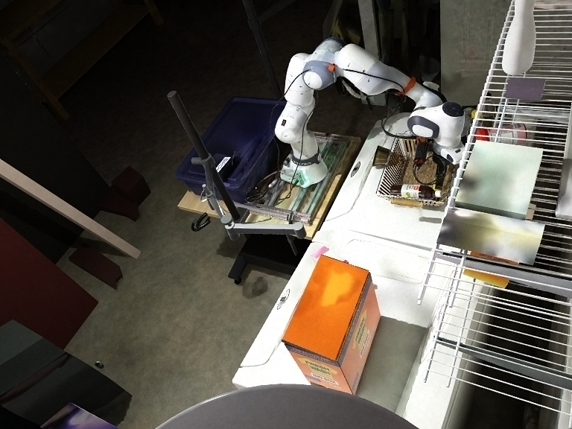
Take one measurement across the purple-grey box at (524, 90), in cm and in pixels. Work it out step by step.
Real span: about 4.7 cm
Edges: (524, 99), (526, 78)
Apparent span = sqrt((526 - 524)^2 + (99 - 78)^2) = 21 px
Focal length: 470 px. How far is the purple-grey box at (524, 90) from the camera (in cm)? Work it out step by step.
Depth = focal length * real span / apparent span = 470 * 4.7 / 21 = 105.2 cm
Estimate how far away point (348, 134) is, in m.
3.478
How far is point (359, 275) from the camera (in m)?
1.329
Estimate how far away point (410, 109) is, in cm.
346.9
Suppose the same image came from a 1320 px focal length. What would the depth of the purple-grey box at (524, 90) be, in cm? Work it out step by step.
Depth = focal length * real span / apparent span = 1320 * 4.7 / 21 = 295.4 cm
